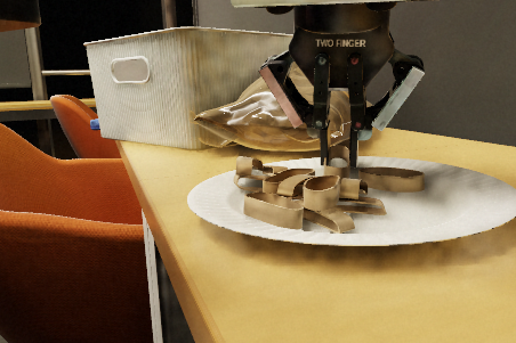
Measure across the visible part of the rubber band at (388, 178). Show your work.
Actual size ≈ 5.5 cm
Opposite edges: (358, 176), (424, 182)
Size in the image = √((424 − 358)² + (182 − 176)²) = 66 px
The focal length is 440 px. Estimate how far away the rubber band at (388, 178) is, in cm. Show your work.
Depth = focal length × actual size ÷ size in the image = 440 × 5.5 ÷ 66 = 36.7 cm
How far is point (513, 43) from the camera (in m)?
0.595
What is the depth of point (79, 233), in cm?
59.4
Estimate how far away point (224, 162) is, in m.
0.511
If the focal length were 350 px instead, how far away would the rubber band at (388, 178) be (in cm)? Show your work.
Depth = focal length × actual size ÷ size in the image = 350 × 5.5 ÷ 66 = 29.2 cm
